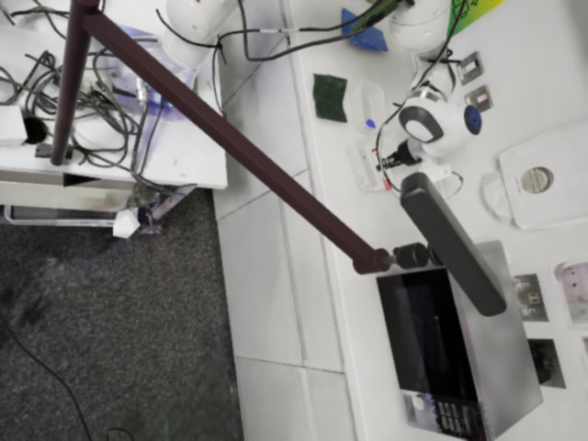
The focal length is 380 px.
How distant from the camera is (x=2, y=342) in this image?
4.339 ft

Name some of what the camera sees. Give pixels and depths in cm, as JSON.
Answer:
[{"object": "cabinet door", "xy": [277, 319], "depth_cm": 134.2}, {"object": "clear plastic box", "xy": [370, 96], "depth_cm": 130.0}]

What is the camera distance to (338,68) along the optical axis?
4.112 feet

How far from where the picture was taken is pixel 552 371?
3.747ft

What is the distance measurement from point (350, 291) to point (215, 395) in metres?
0.980

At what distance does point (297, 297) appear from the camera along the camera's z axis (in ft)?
4.156

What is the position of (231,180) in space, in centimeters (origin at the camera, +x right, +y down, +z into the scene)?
(-26.0, -16.7, 159.1)

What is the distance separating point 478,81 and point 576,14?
303 millimetres

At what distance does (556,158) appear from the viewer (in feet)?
3.278

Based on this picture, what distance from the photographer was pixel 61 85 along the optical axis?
562mm

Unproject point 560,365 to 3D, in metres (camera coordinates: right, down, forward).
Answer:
(0.791, 0.429, 1.126)

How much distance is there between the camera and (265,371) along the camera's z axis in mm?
1429

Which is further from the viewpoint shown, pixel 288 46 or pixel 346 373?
pixel 288 46

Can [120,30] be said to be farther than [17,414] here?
No

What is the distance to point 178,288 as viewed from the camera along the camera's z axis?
5.568 ft

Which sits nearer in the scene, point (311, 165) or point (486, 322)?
point (486, 322)

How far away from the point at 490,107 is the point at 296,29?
866mm

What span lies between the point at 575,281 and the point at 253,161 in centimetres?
109.3
